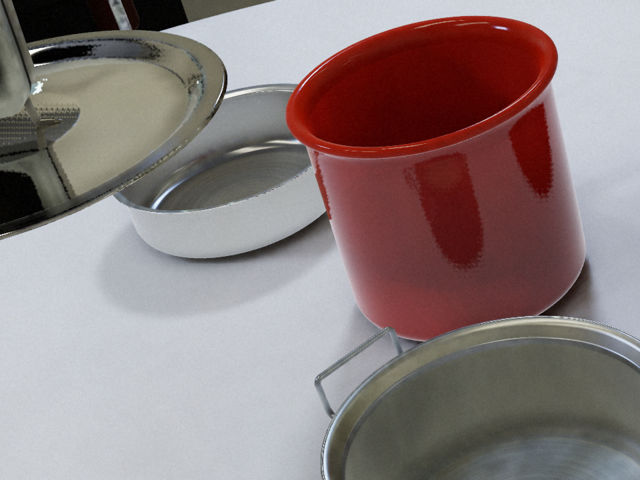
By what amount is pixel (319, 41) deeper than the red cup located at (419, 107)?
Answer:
0.198 meters.
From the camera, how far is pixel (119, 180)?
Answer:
0.322 meters.
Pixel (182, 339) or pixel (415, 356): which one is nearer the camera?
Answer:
Pixel (415, 356).
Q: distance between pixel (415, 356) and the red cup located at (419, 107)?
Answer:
0.133 meters.
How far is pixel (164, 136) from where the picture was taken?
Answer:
0.342 meters.
